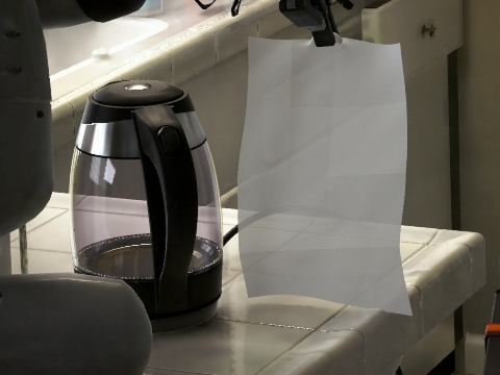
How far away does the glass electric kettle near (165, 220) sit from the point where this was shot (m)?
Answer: approx. 2.65 meters
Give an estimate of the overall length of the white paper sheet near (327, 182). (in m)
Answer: approx. 0.27 meters
